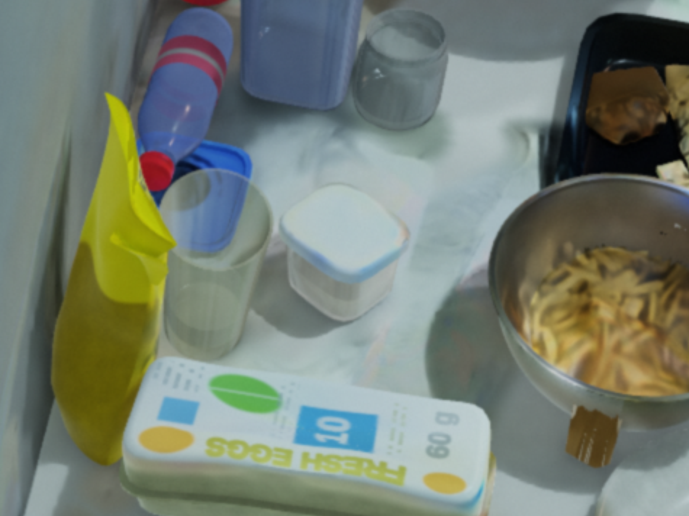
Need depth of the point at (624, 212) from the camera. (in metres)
2.01 metres
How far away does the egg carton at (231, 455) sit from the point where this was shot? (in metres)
1.80 metres
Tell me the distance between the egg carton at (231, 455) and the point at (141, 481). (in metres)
0.07 metres
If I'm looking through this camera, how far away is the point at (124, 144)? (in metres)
1.77 metres
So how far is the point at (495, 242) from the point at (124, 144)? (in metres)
0.32 metres
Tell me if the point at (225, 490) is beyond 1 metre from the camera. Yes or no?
yes
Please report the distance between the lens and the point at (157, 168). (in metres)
2.01 metres
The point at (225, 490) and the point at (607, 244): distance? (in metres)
0.38 metres
